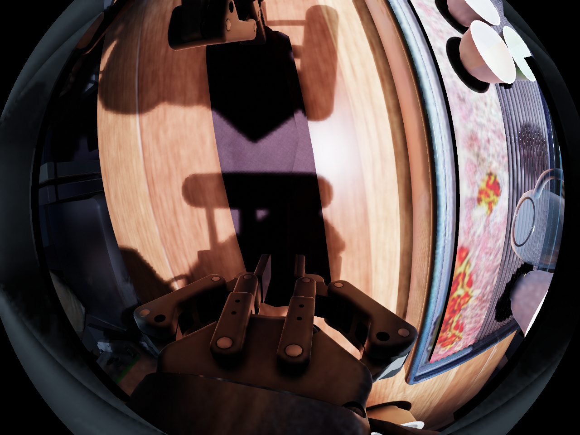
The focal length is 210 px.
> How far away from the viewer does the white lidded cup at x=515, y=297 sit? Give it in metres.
about 0.131 metres
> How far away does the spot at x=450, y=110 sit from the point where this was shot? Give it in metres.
about 0.113 metres
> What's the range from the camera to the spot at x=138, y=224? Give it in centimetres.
about 19.4 centimetres
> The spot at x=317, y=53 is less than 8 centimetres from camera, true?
no
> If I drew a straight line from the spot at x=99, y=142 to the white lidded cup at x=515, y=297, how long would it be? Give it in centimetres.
about 53.5 centimetres
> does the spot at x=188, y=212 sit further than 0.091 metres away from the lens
yes
